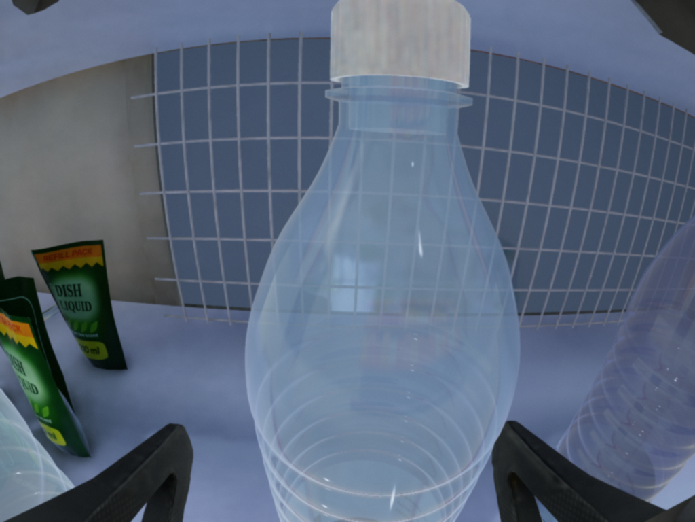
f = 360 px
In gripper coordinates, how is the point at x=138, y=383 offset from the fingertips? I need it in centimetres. 22.2 left, 16.9 down, 19.2 forward
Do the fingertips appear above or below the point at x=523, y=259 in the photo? Below.
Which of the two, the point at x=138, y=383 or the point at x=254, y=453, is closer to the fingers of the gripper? point at x=254, y=453
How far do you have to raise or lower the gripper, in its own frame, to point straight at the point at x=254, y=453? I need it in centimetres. 17.6 down
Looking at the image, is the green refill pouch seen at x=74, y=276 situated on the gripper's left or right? left
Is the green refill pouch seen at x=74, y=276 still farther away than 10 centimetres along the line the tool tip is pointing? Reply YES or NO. YES.
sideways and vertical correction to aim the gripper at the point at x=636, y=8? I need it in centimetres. 14.8 right, 15.9 up
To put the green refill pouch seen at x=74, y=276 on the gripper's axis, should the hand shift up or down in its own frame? down
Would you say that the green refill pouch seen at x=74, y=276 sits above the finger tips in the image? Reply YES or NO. YES.
